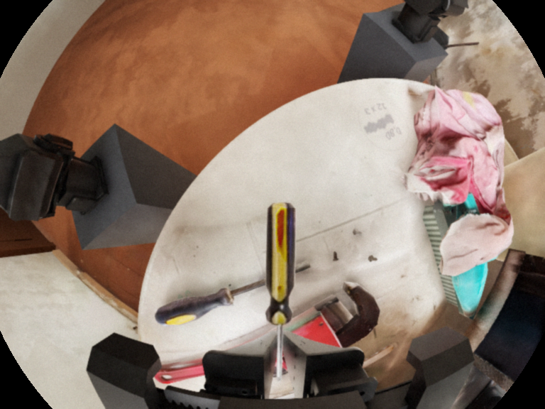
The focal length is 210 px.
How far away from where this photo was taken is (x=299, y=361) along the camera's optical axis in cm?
8.3

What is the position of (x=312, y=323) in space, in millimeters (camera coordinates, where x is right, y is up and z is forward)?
(38, -113, 172)

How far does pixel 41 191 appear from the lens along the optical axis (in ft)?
0.346

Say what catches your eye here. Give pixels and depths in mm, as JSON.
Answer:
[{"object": "long flat metal strip", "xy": [376, 355], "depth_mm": 185}, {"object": "dark blue screwdriver", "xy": [198, 304], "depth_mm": 180}]

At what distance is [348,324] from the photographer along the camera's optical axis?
18.0 centimetres

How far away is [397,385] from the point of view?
6.2 centimetres

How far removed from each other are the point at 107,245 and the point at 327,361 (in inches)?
14.04

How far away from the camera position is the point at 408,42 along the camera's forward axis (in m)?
0.233

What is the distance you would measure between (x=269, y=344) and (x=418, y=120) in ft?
0.937

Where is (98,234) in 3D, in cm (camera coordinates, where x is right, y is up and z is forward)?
(-24.2, -4.2, 21.4)

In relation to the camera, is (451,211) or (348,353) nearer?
(348,353)

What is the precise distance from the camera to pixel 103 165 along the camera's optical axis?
0.735ft

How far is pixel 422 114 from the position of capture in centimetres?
19.0

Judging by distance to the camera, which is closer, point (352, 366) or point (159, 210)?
point (352, 366)

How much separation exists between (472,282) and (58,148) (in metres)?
0.436

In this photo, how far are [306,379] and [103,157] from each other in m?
0.338

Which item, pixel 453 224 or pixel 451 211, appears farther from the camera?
pixel 451 211

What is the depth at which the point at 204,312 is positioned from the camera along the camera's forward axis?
0.181 metres
